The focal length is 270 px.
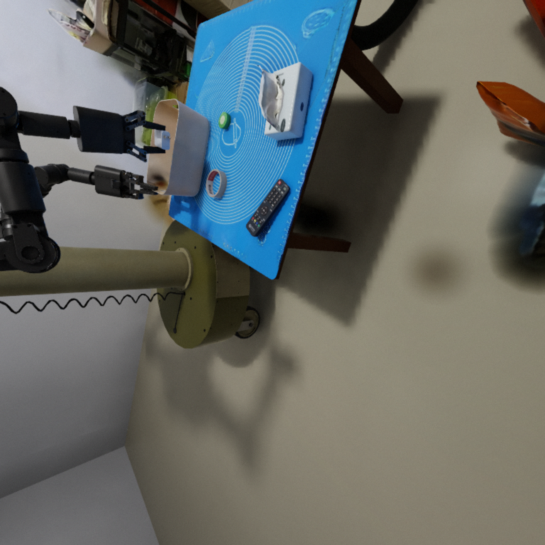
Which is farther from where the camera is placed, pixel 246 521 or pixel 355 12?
pixel 246 521

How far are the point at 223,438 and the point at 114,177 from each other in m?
1.504

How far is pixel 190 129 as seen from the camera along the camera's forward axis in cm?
84.2

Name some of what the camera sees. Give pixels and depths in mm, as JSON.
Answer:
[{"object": "black remote control", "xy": [263, 215], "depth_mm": 683}, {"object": "white tissue pack", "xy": [297, 74], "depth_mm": 569}, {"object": "tape roll", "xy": [212, 177], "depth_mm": 873}]

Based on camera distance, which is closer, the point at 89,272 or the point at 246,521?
the point at 89,272

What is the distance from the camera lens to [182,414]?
198.8 centimetres

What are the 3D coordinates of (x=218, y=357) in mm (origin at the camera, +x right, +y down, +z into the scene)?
(-324, 513, 1643)

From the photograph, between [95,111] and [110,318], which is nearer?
[95,111]

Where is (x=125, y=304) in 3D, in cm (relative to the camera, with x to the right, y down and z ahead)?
(-123.2, 26.5, 228.3)

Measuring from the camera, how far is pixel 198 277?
1.114m

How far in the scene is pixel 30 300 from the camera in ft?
6.015

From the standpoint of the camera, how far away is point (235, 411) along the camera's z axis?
152.8cm

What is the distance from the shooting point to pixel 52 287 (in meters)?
0.848

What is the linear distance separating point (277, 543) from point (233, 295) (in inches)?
48.88

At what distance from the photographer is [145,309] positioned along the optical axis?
242.0 cm

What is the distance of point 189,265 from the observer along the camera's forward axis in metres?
1.140

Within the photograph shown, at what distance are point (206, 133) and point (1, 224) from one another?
0.845 meters

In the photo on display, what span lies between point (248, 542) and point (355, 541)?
782 mm
